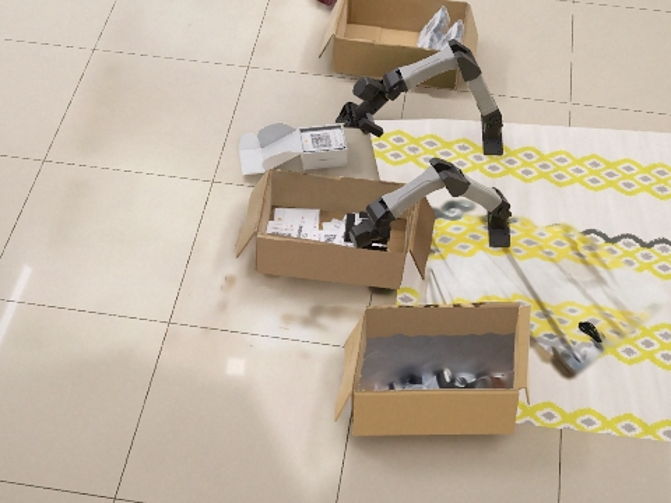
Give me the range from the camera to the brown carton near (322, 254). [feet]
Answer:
11.2 ft
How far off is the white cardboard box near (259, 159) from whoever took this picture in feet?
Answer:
12.6 ft
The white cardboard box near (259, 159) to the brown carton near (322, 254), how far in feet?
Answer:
1.9 ft
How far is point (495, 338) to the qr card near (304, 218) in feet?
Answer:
2.6 ft
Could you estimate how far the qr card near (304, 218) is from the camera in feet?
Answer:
12.0 ft
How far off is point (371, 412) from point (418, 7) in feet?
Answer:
5.8 ft
